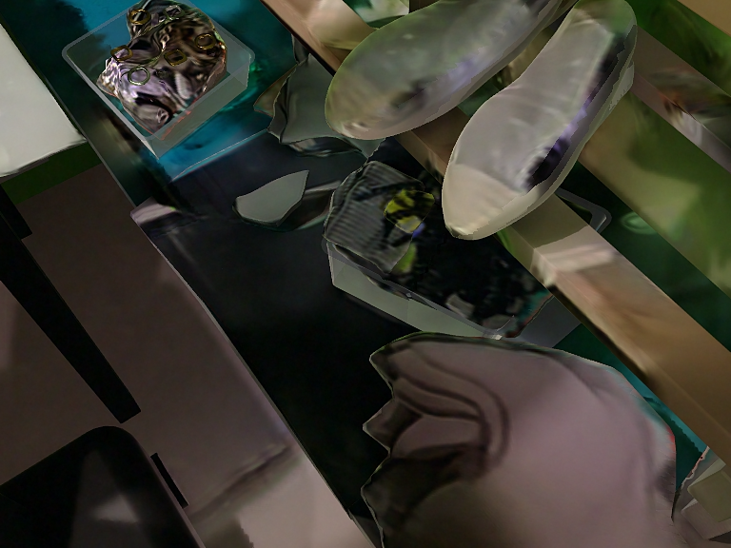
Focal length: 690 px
[request] How far is the spot at pixel column 651, row 346 to the off-white shoe located at column 528, row 136?
a. 5 inches
b. 11 inches
[reply] a. 5 inches
[request] The spot at pixel column 600, row 379: how much farther than the off-white shoe located at column 528, row 136?
a. 11 inches
b. 7 inches
[reply] b. 7 inches
[request] In three-dimensional space, how far apart are the spot at pixel column 547, row 131 and the spot at pixel column 396, row 461?
a. 19 inches
b. 11 inches
[reply] b. 11 inches
[request] closest to cam between the spot at pixel column 651, row 346 and the spot at pixel column 396, row 461?
a. the spot at pixel column 651, row 346
b. the spot at pixel column 396, row 461
[reply] a. the spot at pixel column 651, row 346
[request] How much distance lies between the spot at pixel column 386, row 78 and the spot at pixel column 512, row 15, point to point?
a. 11 inches
b. 8 inches
c. 3 inches
d. 5 inches
[reply] c. 3 inches
[request] Report the depth value at the spot at pixel column 547, row 131.
a. 49 inches
b. 27 inches
c. 15 inches
d. 9 inches
[reply] c. 15 inches
